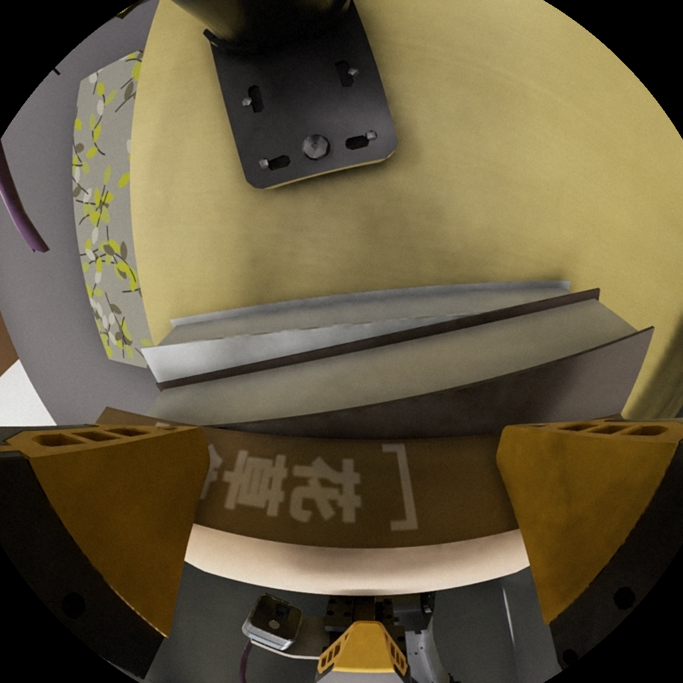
What's the range from the camera to the white book seen at (349, 321)? Give it in cm. Tell me briefly. 13.1 cm from the camera.
The white book seen at (349, 321) and the grey-brown book seen at (548, 343): distance? Give it in cm. Tell me briefly. Close to 9.1 cm.
How far would I have to move to get from the spot at (633, 367) to the spot at (578, 313) in a straight line? Give it in cm. Answer in a sentence. I'd say 3.9 cm.
depth check: the spot at (271, 375) vs the spot at (276, 175), which is farther
Tell me briefly. The spot at (271, 375), I'd say.
How far is the grey-brown book seen at (548, 343) from me, looking through this camera? Give it in cm. Tell me briefly. Around 8.7 cm.
Find the depth of the spot at (299, 149). Give it in cm. Tell me briefly. 9.7 cm from the camera.
What's the depth to the spot at (633, 367)? Give it in cm. Tell me briefly. Roughly 7.2 cm.
From the camera, how far is the spot at (376, 388)? Give it in cm. Tell me briefly. Somewhere near 9.9 cm.
